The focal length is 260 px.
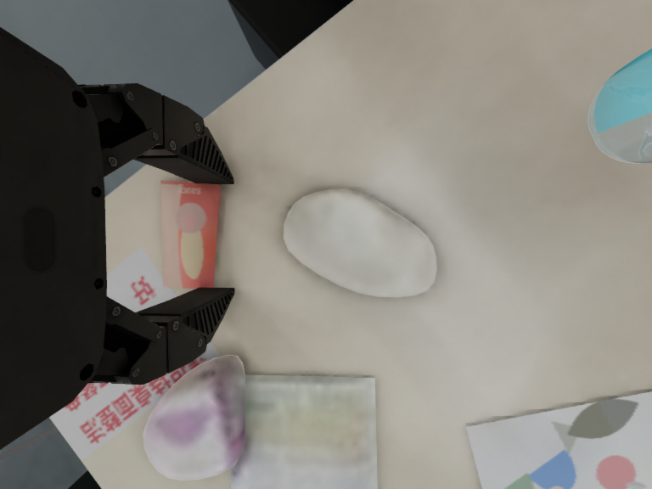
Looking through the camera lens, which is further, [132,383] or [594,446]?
[594,446]

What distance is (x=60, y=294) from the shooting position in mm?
60

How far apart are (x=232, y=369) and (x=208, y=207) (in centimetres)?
11.5

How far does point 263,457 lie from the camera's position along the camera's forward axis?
0.190 metres

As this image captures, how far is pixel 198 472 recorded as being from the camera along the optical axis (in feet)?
0.586

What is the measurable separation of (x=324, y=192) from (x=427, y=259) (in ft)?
0.273

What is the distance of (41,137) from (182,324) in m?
0.100

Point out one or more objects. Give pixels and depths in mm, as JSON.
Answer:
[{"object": "small red packet", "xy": [200, 206], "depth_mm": 187}]

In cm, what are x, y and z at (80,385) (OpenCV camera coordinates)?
(-6.1, 3.5, 6.5)

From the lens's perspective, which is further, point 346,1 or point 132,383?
point 346,1

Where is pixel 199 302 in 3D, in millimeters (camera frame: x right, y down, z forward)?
(-75, 34, 153)

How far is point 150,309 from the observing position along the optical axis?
0.138 m

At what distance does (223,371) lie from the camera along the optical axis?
7.03 inches

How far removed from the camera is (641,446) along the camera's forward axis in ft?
0.590

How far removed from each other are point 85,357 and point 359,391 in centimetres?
16.8

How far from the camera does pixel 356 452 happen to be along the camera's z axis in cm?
18.7

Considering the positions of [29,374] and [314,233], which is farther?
[314,233]

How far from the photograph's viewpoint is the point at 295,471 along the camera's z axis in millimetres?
188
